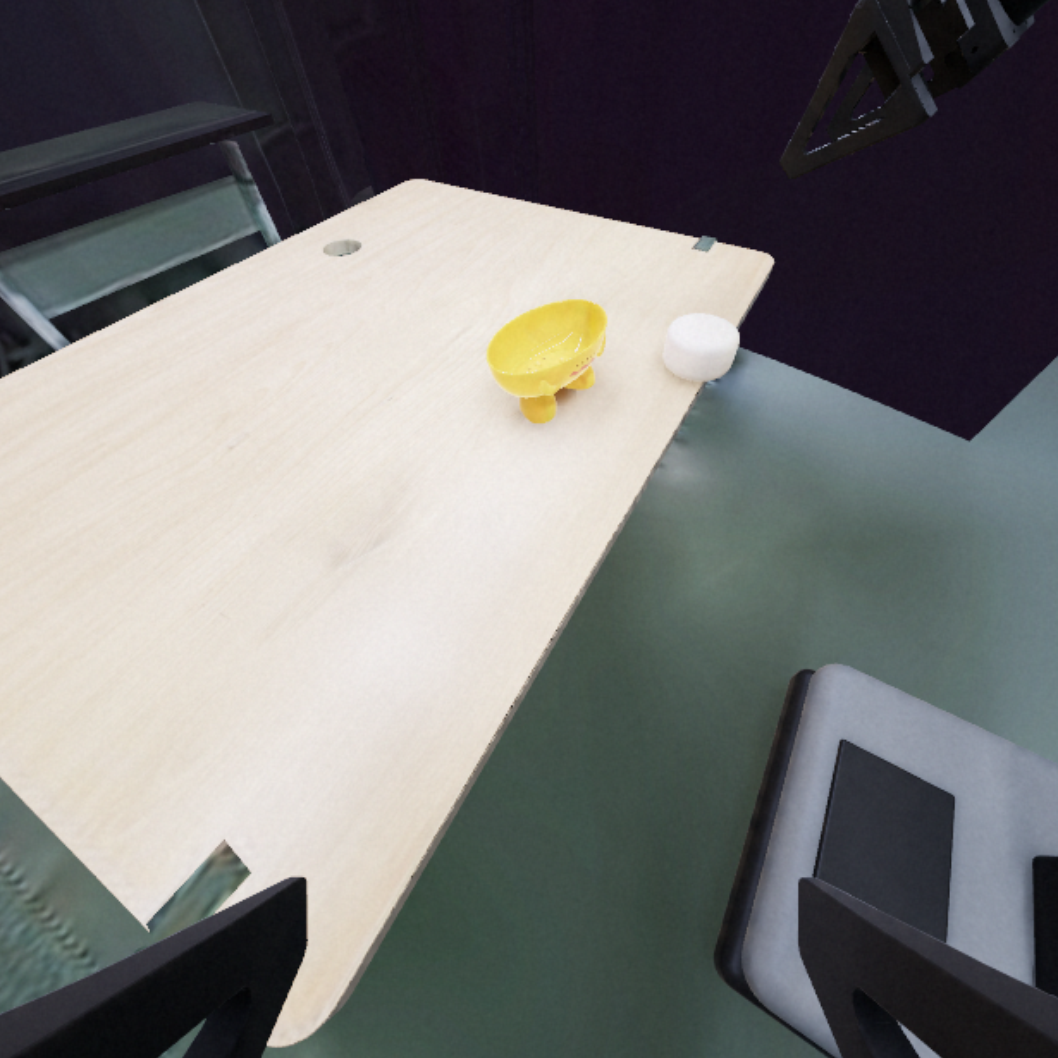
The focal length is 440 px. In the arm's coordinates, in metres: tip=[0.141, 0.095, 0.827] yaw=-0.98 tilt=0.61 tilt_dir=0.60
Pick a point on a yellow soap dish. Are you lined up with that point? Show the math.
Yellow soap dish: pixel (542, 351)
Where the gripper would land if it went straight down: (558, 847)
Offset right in the picture ≈ -0.014 m
Offset up in the picture ≈ 0.384 m
Picture right, in the arm's axes = (cos(yaw), sin(yaw)) = (cos(-0.98), sin(-0.98)) = (0.557, -0.830)
Picture up, in the arm's axes = (-sin(yaw), cos(yaw)) = (0.830, 0.557)
Move = offset right · picture right + offset up · picture up = -0.014 · (0.557, -0.830) + 0.384 · (0.830, 0.557) = (0.311, 0.226) m
Target = tip + move = (0.141, 0.095) + (0.311, 0.226) = (0.452, 0.321) m
Length of the move = √(0.311² + 0.226²) = 0.384 m
Lined up (within 0.02 m)? 0.384 ≥ 0.02, so no
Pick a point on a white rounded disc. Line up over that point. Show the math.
White rounded disc: pixel (711, 358)
Where the gripper would land if it went straight down: (558, 847)
Offset right in the picture ≈ 0.136 m
Offset up in the picture ≈ 0.366 m
Picture right, in the arm's axes = (cos(yaw), sin(yaw)) = (cos(-0.98), sin(-0.98)) = (0.557, -0.830)
Picture up, in the arm's axes = (-sin(yaw), cos(yaw)) = (0.830, 0.557)
Move = offset right · picture right + offset up · picture up = 0.136 · (0.557, -0.830) + 0.366 · (0.830, 0.557) = (0.380, 0.091) m
Target = tip + move = (0.141, 0.095) + (0.380, 0.091) = (0.521, 0.186) m
Length of the move = √(0.380² + 0.091²) = 0.391 m
Lined up before moving (within 0.02 m)? 0.391 ≥ 0.02, so no
